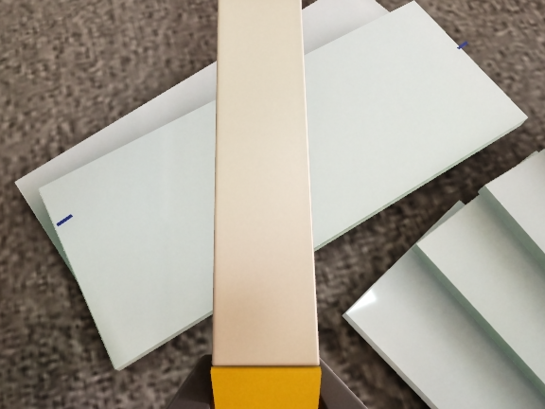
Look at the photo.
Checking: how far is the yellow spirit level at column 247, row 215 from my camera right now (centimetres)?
8.1 centimetres

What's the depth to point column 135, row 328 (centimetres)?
13.5 centimetres

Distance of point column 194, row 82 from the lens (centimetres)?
18.0 centimetres

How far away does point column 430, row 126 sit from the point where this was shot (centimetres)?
16.8 centimetres

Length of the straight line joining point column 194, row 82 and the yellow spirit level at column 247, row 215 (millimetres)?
113 millimetres

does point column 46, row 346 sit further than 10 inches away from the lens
No

